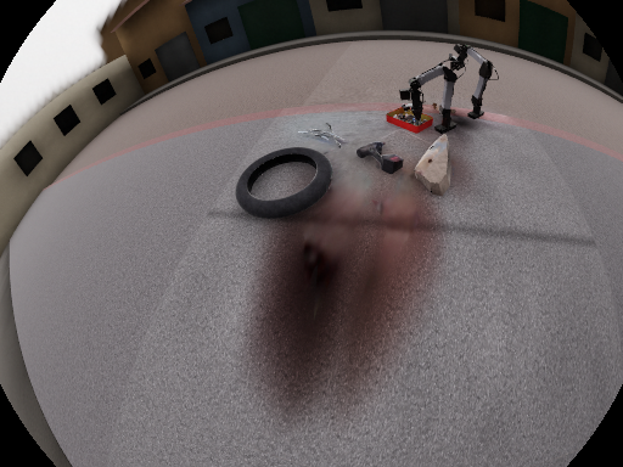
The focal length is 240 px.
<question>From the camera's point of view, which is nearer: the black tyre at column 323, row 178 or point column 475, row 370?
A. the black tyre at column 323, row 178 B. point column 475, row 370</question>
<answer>B</answer>
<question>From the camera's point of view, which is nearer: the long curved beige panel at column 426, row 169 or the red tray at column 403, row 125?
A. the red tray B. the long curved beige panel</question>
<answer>B</answer>
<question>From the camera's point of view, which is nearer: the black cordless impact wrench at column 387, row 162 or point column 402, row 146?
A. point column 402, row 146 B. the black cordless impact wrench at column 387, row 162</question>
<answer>B</answer>
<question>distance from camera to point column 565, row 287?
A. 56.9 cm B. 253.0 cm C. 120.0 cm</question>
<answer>A</answer>
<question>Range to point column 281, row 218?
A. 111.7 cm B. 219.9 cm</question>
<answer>A</answer>
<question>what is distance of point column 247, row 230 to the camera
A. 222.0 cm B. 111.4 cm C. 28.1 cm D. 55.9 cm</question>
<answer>B</answer>
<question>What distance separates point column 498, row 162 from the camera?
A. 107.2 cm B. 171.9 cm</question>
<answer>A</answer>
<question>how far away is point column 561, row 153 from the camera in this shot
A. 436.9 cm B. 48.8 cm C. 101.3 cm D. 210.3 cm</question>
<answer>C</answer>
